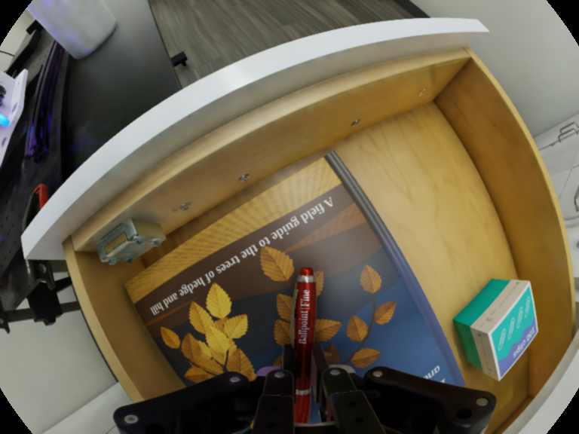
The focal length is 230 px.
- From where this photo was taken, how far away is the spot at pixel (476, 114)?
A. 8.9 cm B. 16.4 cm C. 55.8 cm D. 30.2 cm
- B
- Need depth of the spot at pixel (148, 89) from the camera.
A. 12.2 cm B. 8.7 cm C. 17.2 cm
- C
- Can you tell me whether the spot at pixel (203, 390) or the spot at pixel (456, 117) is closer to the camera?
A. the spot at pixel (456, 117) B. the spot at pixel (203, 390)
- B
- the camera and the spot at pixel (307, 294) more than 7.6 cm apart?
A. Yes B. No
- A
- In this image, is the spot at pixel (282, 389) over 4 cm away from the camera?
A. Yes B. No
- A
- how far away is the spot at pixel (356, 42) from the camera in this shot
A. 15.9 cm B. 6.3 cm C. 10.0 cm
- C
